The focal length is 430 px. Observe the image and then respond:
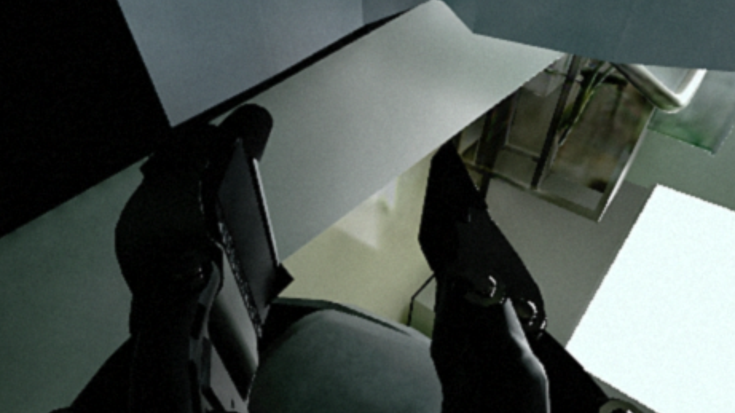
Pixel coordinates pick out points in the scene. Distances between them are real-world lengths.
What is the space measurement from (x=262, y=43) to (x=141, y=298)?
0.148m

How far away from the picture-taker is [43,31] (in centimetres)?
13.7

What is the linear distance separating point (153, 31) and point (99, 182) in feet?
0.210

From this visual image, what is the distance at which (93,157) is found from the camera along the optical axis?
0.167 m

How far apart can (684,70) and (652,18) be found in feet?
4.612

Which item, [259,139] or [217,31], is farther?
[217,31]

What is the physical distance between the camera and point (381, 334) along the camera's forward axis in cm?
34.7

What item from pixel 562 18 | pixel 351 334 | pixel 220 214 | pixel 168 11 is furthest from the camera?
pixel 351 334

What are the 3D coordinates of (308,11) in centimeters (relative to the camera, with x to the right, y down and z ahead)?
(-2.9, -9.7, 21.5)

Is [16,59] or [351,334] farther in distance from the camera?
[351,334]

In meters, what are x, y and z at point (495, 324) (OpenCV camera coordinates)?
(0.022, 0.020, 0.076)

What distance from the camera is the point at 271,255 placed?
0.127m

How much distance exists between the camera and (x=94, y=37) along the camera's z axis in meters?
0.150

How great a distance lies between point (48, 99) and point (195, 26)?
0.061 metres

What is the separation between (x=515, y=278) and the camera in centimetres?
9.5

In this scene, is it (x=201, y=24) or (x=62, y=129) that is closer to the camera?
(x=62, y=129)

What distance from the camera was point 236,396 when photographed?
0.088m

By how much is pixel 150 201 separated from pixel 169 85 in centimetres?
11.5

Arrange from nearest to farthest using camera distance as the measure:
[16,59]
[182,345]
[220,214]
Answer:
1. [182,345]
2. [220,214]
3. [16,59]

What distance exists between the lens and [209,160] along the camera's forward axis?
8.7cm

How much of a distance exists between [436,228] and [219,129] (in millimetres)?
57

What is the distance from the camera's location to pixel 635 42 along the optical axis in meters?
0.198

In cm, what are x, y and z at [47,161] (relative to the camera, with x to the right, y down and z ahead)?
(-11.7, -1.6, 15.4)
